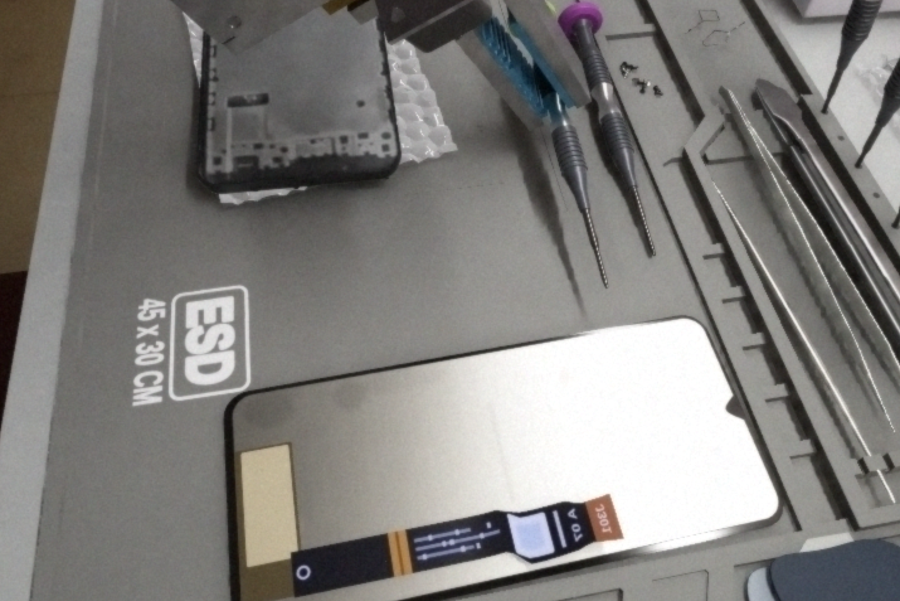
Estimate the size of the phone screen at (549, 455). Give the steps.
Physical span ~ 15.9 cm
Edges: (227, 520), (746, 416)
Apparent span = sqrt((746 - 227)**2 + (520 - 416)**2) = 529 px
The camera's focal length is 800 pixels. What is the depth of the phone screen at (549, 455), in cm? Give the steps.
Depth = focal length * physical span / apparent span = 800 * 15.9 / 529 = 24.0 cm
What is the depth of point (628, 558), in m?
0.23
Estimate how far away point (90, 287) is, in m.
0.27
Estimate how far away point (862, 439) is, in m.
0.25
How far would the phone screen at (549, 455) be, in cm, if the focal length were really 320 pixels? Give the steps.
Depth = focal length * physical span / apparent span = 320 * 15.9 / 529 = 9.6 cm
